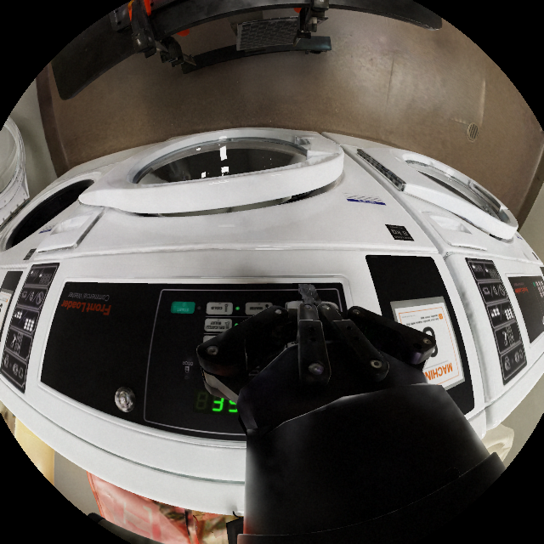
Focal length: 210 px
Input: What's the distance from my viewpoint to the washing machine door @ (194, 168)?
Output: 54.3 centimetres
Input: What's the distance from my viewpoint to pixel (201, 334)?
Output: 16.3 centimetres
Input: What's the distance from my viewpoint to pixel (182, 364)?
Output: 14.8 centimetres
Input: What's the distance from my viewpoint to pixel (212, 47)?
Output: 50.1 centimetres
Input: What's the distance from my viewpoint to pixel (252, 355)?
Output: 10.9 centimetres
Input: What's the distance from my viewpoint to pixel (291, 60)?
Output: 57.4 centimetres
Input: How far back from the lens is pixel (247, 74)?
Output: 62.0 centimetres
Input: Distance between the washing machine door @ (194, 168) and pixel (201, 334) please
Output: 54.8 centimetres
